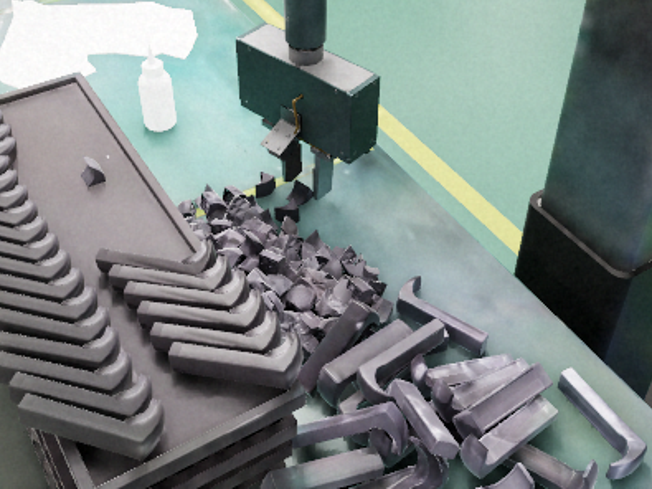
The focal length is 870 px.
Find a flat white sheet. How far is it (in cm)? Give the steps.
Pixel: (51, 40)
Opposite edges: (3, 44), (193, 46)
Span in pixels = √((193 - 3)² + (46 - 44)²) = 190 px
True span ≈ 25.6 cm
Distance from the camera = focal length · true span / span in pixels = 870 · 25.6 / 190 = 117.2 cm
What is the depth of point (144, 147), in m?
1.02
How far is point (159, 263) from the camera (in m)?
0.70
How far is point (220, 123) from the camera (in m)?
1.06
